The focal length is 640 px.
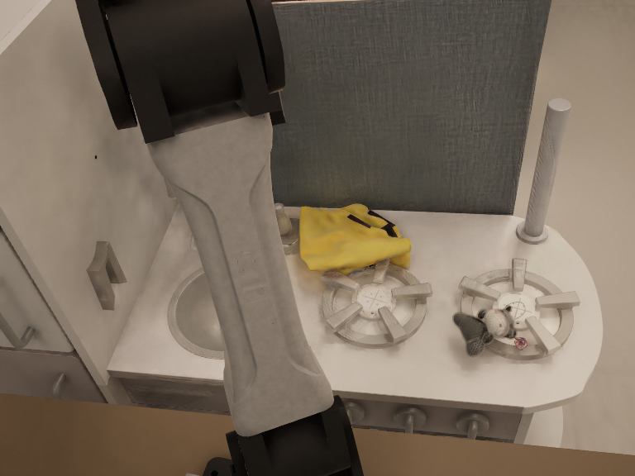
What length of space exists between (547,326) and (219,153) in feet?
1.796

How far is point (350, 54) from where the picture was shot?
739 millimetres

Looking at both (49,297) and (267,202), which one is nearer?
(267,202)

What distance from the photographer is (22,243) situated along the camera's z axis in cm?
58.2

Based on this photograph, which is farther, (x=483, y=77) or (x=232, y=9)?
(x=483, y=77)

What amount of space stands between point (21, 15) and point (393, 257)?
1.638 ft

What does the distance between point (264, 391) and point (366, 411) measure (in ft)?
1.302

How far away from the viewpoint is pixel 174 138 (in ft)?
1.049

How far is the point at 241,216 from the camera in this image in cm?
34.4

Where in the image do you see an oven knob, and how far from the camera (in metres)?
[411, 413], 0.726 metres

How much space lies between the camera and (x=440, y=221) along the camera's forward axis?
0.883 meters

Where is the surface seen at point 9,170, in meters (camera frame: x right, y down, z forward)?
(-0.270, -0.059, 0.557)

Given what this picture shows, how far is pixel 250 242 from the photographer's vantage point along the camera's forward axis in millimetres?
351

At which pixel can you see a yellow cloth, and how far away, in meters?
(352,245), 0.806 meters

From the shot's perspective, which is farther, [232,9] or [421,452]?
[421,452]

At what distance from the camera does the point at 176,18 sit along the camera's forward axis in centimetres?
30.3

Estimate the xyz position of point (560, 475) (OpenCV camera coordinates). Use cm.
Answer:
(20.2, 19.7, 52.8)

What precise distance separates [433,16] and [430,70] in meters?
0.066

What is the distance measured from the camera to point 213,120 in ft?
1.095
